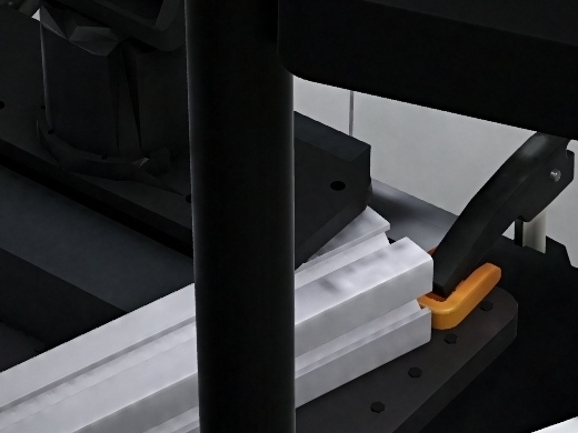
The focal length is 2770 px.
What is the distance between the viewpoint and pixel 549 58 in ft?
1.992

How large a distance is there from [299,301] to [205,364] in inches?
13.17

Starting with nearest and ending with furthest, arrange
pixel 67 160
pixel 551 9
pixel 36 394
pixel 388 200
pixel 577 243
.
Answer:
1. pixel 551 9
2. pixel 36 394
3. pixel 67 160
4. pixel 388 200
5. pixel 577 243

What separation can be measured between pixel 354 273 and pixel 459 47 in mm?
448

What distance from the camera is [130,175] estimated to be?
3.527ft

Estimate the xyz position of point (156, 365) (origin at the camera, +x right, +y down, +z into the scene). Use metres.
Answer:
(-0.049, 0.055, 1.016)

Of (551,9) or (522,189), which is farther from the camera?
(522,189)

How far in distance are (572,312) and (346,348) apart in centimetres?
11.4

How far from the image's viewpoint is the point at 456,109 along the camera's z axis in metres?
0.624

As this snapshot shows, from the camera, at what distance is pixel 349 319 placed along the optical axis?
1052 millimetres

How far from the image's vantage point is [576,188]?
1513 mm

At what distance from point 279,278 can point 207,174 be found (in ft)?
0.123

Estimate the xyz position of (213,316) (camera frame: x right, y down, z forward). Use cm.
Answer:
(-1.9, 2.5, 69.7)

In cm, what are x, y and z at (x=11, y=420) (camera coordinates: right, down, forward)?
(-10.1, 7.4, 100.8)

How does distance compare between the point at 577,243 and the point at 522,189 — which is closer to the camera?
the point at 522,189

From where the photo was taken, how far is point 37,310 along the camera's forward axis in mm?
1083

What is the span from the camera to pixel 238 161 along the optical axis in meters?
0.663

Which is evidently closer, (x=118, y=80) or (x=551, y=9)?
(x=551, y=9)

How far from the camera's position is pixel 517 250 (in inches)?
45.70

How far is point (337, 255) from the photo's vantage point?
107.7cm

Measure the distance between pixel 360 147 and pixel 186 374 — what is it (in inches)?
6.21

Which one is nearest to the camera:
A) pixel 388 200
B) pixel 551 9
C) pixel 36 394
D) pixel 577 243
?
pixel 551 9

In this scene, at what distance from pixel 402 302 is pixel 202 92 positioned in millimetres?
422
